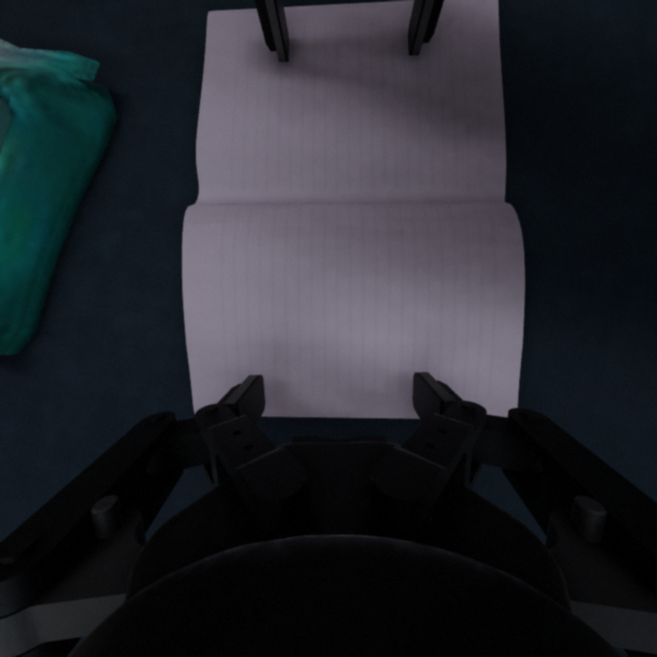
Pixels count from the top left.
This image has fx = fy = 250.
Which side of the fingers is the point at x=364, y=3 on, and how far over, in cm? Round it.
2 centimeters right.

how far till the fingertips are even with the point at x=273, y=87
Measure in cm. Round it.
7 centimeters.

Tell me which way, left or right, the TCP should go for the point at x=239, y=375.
Left.

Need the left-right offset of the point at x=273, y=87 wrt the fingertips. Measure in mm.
47 millimeters left.

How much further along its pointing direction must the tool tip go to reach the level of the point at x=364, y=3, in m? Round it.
0.08 meters.

